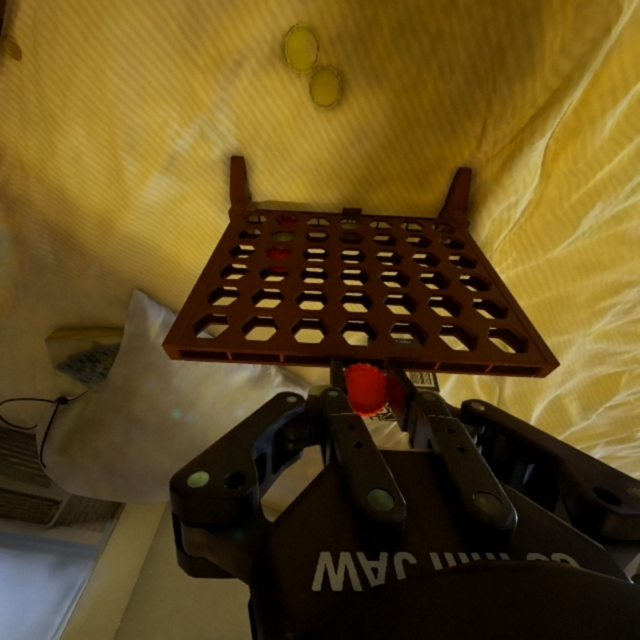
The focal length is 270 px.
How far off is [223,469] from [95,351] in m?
0.624

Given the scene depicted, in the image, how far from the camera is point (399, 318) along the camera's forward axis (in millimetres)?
197

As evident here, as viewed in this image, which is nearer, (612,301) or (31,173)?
(31,173)

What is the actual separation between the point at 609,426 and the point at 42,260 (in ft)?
4.000

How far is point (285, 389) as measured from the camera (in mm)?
585

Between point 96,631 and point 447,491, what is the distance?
1.413 meters

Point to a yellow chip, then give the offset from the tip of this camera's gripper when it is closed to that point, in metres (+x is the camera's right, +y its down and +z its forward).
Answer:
(319, 82), offset (-0.027, -0.267, 0.093)

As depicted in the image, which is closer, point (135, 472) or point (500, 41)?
point (500, 41)

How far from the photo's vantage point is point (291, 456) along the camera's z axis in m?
0.112

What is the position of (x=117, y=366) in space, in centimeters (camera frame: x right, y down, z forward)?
(-34.1, 7.8, 45.0)

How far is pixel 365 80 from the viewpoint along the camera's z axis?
25.9 cm

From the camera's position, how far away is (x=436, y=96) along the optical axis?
0.261 metres

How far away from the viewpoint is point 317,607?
4.8 cm

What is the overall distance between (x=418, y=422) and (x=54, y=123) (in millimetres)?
434

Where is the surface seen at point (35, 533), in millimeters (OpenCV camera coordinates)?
(-893, 671, 840)

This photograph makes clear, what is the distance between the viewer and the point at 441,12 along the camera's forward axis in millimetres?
220

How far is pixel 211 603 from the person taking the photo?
3.566ft

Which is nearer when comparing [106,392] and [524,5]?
[524,5]
